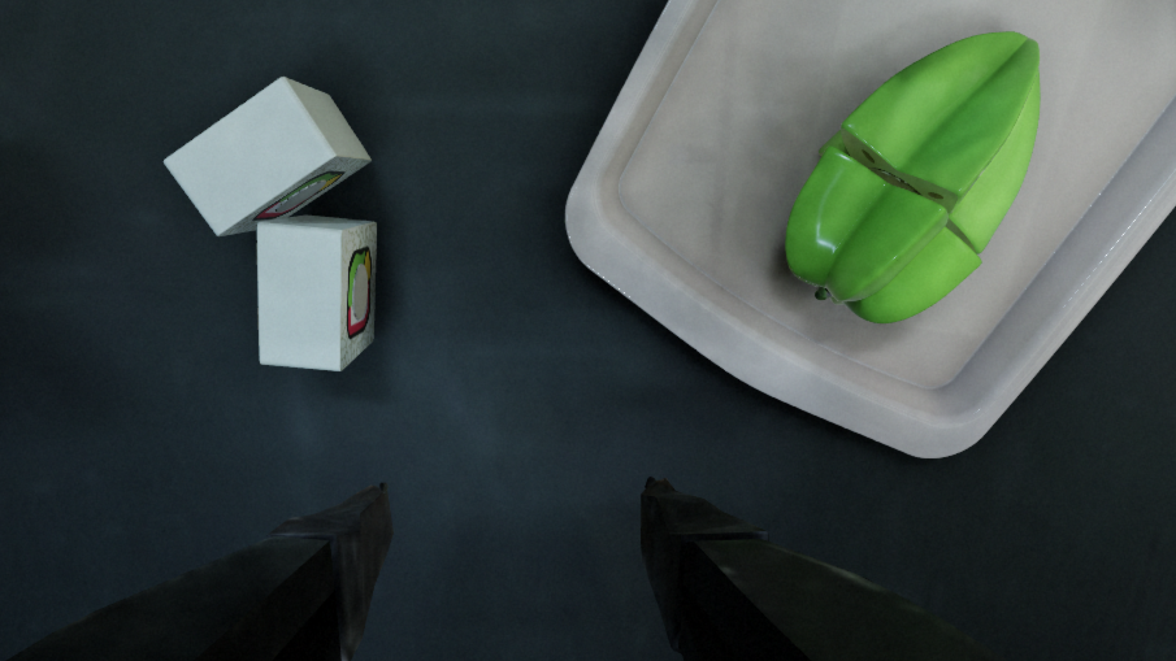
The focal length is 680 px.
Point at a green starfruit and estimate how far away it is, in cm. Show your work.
Pixel: (907, 257)
Opposite edges: (793, 205), (951, 291)
Size in the image = √((951 − 793)² + (291 − 205)²) = 180 px
Physical size ≈ 4.7 cm
Distance from the camera = focal length × physical size / size in the image = 680 × 4.7 / 180 = 17.8 cm
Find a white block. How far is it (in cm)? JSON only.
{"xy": [285, 166], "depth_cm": 16.5}
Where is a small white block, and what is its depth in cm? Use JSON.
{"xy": [308, 300], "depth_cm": 17.4}
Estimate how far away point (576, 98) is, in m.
0.197
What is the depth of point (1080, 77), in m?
0.193
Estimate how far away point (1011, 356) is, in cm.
20.7
